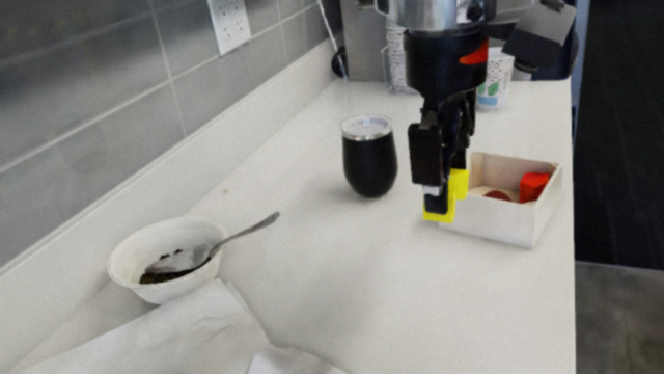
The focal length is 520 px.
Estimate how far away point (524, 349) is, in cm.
52.8
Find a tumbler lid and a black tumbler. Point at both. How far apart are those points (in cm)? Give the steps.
Tumbler lid: at (357, 128), depth ≈ 82.6 cm
Black tumbler: at (378, 178), depth ≈ 79.7 cm
Gap in the image plane ≈ 8.5 cm
Depth gap = 82.6 − 79.7 = 2.9 cm
Distance = √(gap in the image plane² + depth gap²) = √(8.5² + 2.9²) = 9.0 cm
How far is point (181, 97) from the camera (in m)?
0.863
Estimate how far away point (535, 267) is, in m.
0.636
